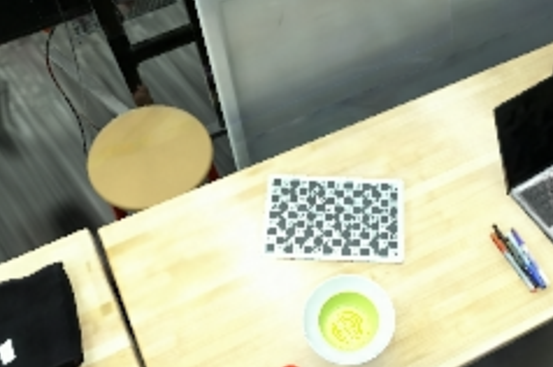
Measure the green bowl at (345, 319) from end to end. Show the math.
Actual span ≈ 11.9 cm
Endpoints: (327, 299), (371, 343)
Span in the image = √((371 - 327)² + (343 - 299)²) = 62 px
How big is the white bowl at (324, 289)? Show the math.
Actual span ≈ 17.6 cm
Endpoints: (302, 319), (394, 319)
Span in the image = 394 - 302 = 92 px
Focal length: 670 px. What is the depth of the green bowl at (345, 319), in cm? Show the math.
Depth = focal length · actual span / span in the image = 670 · 11.9 / 62 = 128.6 cm
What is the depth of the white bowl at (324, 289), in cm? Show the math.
Depth = focal length · actual span / span in the image = 670 · 17.6 / 92 = 128.2 cm
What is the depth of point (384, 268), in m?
1.39
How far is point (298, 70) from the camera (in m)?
1.56
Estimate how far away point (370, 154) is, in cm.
153.1
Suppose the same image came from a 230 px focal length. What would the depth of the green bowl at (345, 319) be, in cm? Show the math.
Depth = focal length · actual span / span in the image = 230 · 11.9 / 62 = 44.1 cm
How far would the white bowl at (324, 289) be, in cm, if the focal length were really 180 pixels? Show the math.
Depth = focal length · actual span / span in the image = 180 · 17.6 / 92 = 34.4 cm
